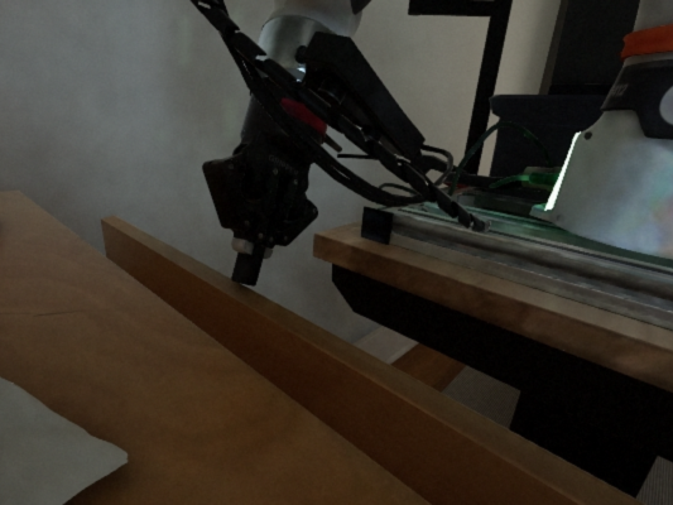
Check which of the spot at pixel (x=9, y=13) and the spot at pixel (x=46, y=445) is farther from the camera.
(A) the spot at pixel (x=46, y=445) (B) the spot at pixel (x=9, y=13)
B
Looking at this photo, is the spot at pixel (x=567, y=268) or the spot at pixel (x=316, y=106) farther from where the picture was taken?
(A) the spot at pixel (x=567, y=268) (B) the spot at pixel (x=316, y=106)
A
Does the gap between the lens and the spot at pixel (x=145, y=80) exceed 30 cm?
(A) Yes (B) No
A
